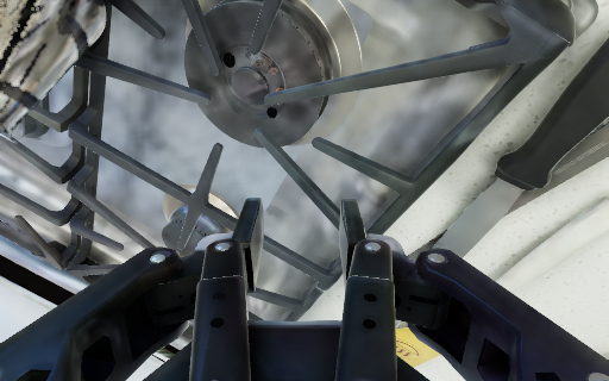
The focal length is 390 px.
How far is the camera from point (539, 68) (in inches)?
7.80

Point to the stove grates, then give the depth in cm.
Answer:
(538, 42), 19.0 cm

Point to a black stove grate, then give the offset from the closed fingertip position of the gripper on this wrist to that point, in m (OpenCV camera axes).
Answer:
[56, 253], offset (-0.315, 0.068, 0.327)

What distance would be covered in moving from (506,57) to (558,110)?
0.064m

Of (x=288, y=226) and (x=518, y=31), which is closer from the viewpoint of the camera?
(x=518, y=31)

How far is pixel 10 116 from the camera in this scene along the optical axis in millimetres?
211

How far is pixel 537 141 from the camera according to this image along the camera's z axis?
24.8cm

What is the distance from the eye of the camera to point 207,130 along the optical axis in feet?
1.275

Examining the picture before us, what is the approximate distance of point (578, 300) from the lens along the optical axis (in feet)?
1.100

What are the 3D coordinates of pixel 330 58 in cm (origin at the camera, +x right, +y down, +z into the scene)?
(1.9, -9.8, 28.9)

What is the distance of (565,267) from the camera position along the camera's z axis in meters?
0.319

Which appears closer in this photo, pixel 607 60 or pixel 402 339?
pixel 607 60

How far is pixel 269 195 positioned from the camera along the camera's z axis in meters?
0.417

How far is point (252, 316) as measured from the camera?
0.433 metres

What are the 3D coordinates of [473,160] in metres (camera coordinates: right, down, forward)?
(0.126, -0.023, 0.286)

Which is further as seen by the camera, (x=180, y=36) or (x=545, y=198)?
(x=180, y=36)

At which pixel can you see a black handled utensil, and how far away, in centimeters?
(539, 162), 25.3 centimeters

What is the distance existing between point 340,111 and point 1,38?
0.734ft

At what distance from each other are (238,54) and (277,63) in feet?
0.124

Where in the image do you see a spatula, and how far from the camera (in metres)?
(598, 218), 0.273 metres

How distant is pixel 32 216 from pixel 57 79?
37.6 centimetres
